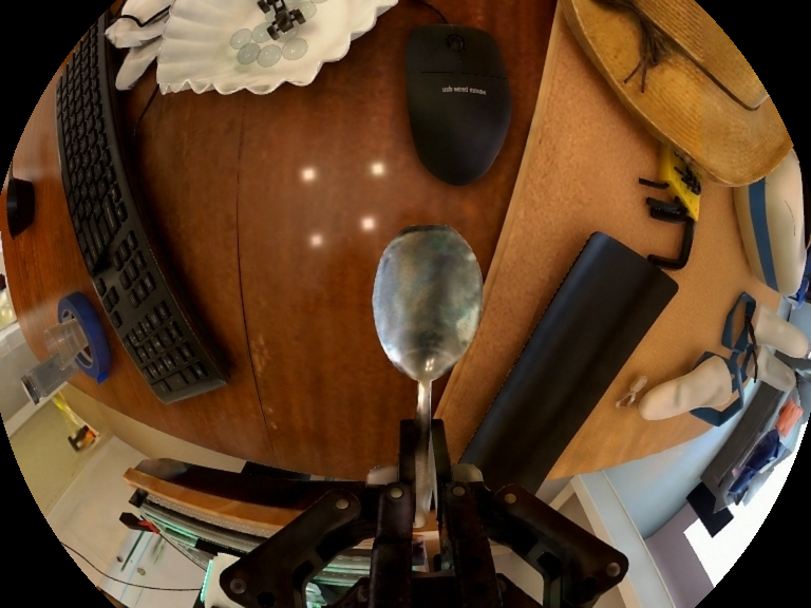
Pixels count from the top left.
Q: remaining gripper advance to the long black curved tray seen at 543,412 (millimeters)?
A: 69
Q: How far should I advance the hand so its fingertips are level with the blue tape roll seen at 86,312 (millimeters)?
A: 63
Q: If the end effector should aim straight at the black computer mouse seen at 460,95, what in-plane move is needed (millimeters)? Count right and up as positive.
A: (21, 165)
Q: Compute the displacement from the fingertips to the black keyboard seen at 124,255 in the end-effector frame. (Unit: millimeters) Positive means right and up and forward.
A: (-238, 89, 56)
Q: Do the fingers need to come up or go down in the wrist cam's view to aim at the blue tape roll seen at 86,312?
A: up
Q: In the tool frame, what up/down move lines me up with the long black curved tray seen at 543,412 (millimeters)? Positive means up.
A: -57
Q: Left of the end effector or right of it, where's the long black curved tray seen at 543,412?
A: right
